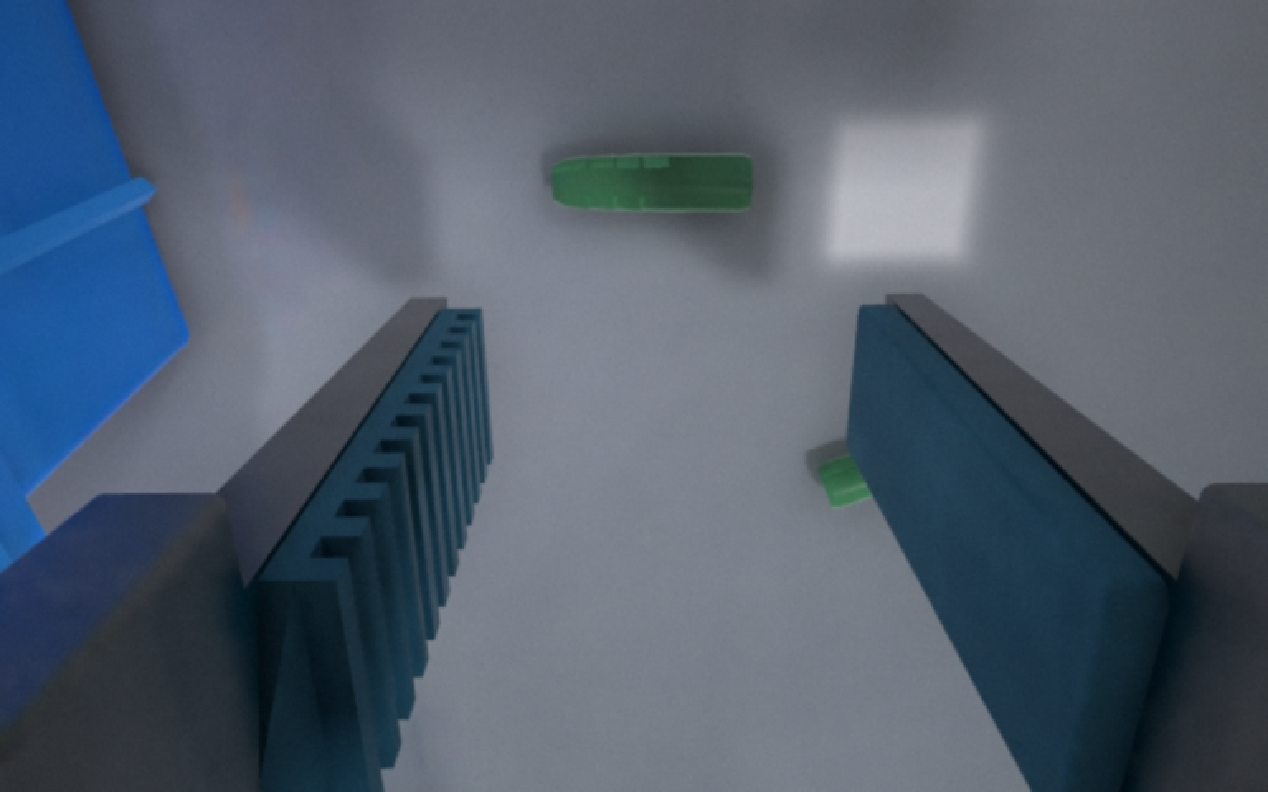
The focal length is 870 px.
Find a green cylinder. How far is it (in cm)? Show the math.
Position in the image: (641, 193)
Edge pixels: (551, 182), (752, 182)
Size in the image = 752 - 551 = 201 px
Physical size: about 2.4 cm
Distance = focal length * physical size / size in the image = 870 * 2.4 / 201 = 10.4 cm
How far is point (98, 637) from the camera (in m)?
0.030
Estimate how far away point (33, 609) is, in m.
0.031
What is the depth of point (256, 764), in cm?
4.2
